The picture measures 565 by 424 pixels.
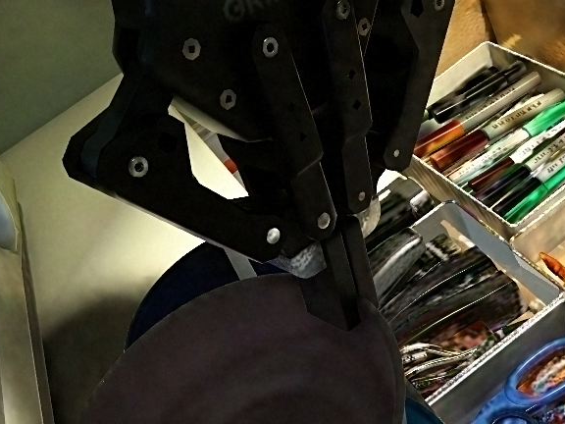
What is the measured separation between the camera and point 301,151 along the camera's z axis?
0.212 meters

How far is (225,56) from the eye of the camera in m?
0.198

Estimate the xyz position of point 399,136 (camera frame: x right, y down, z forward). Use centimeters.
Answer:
(3.6, -2.3, 24.2)

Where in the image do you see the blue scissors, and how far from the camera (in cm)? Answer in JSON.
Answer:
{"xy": [510, 411], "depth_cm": 52.1}

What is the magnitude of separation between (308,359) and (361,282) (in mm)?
49

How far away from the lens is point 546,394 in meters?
0.518

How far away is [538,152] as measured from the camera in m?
0.670

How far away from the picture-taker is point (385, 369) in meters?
0.250

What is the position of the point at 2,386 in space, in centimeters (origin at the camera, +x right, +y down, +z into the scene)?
(-13.7, 8.5, 39.1)

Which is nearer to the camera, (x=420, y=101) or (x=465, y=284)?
(x=420, y=101)

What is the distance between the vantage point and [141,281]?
50.9 cm

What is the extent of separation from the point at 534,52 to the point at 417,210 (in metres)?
0.265

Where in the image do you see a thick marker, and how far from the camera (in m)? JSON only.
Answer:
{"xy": [485, 133], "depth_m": 0.704}

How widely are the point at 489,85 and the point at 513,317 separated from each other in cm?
24.8

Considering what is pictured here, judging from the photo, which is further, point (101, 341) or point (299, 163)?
point (101, 341)

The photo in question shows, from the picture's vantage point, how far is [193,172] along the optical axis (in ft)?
1.891

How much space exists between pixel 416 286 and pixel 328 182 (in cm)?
38.4

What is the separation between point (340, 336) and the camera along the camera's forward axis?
0.273 metres

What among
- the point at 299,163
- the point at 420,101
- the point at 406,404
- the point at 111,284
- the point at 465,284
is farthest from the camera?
the point at 465,284
